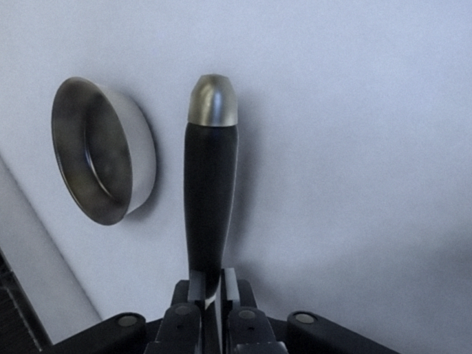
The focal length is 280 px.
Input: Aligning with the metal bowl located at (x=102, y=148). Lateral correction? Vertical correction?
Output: Just 8 cm left and 7 cm up.
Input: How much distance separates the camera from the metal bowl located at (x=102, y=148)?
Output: I'd say 21 cm.
